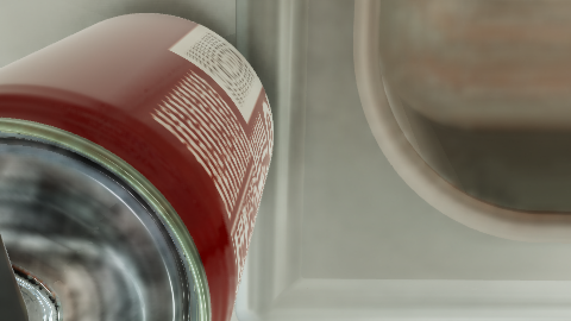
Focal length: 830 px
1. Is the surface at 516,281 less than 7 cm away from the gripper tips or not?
no
